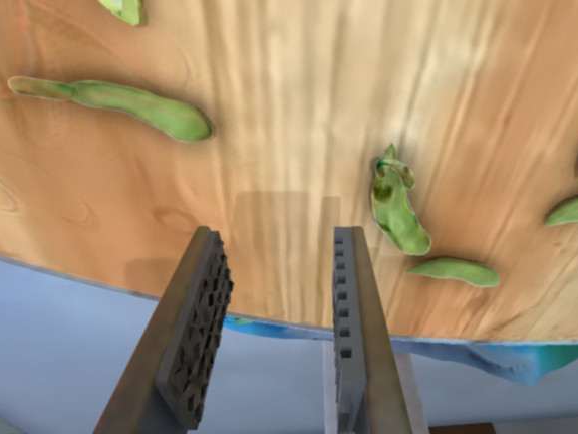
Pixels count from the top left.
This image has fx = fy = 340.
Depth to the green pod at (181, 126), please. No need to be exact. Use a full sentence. The green pod at (181, 126) appears at a camera distance of 11 centimeters.
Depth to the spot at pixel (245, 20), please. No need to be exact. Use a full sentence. The spot at pixel (245, 20) appears at a camera distance of 10 centimeters.
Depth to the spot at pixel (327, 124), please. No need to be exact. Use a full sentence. The spot at pixel (327, 124) appears at a camera distance of 12 centimeters.
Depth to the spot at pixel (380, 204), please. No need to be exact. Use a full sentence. The spot at pixel (380, 204) appears at a camera distance of 13 centimeters.
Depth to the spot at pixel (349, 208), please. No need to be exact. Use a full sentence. The spot at pixel (349, 208) appears at a camera distance of 14 centimeters.
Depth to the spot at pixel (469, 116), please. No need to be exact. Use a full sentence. The spot at pixel (469, 116) appears at a camera distance of 11 centimeters.
